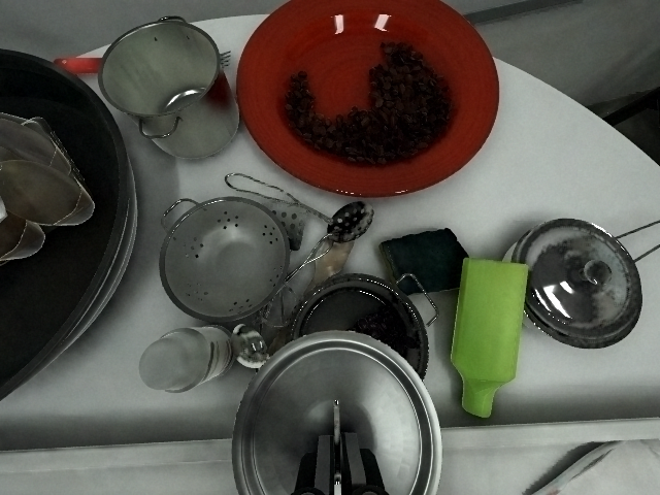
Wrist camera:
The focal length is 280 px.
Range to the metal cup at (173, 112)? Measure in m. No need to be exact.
0.21 metres
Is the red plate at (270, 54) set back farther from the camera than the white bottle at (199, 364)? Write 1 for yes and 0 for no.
1
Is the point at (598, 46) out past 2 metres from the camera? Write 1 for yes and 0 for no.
0
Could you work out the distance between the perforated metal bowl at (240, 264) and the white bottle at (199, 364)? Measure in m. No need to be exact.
0.09 metres
